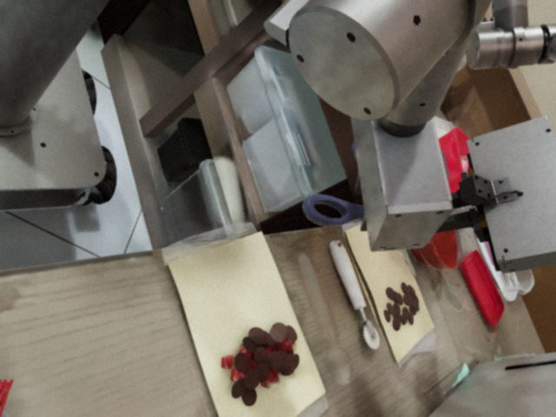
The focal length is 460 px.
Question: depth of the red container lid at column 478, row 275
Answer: I'd say 111 centimetres.

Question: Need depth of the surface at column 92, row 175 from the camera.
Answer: 117 centimetres.

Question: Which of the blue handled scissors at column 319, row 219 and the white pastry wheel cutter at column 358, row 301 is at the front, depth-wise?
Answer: The nearer one is the blue handled scissors.

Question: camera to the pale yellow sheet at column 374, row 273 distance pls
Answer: About 79 centimetres.

